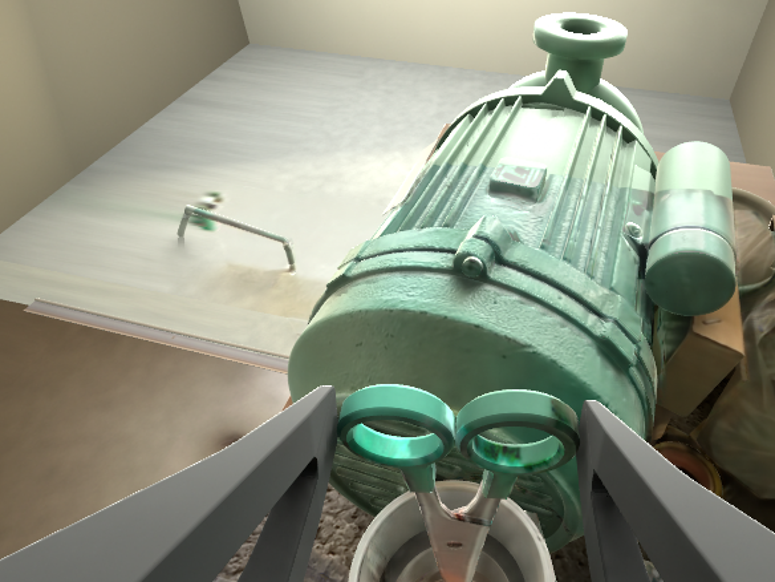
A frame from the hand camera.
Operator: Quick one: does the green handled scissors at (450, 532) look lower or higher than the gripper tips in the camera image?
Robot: lower
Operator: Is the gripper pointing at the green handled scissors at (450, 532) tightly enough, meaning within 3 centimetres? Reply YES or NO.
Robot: NO
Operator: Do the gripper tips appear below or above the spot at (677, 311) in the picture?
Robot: below
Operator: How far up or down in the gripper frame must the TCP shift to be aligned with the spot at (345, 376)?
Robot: down by 6.4 centimetres
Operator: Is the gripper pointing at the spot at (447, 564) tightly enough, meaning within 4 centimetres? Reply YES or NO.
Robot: NO
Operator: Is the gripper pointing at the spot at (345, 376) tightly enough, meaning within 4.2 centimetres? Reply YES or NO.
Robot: NO
